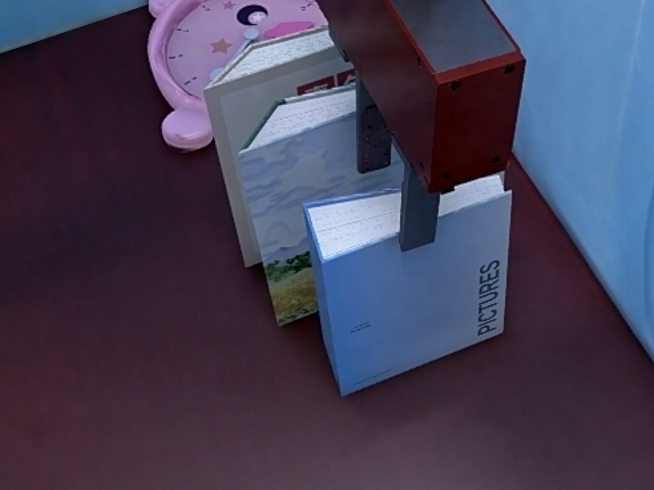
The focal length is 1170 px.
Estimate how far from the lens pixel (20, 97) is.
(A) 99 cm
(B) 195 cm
(A)
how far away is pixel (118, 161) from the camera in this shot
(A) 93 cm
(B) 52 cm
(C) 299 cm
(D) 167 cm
(A)
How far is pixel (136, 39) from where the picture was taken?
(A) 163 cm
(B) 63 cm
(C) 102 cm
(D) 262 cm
(C)
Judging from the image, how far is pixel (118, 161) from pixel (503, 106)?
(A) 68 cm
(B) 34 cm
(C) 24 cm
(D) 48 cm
(D)
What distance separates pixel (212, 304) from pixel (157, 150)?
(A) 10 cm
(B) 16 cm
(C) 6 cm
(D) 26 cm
(B)
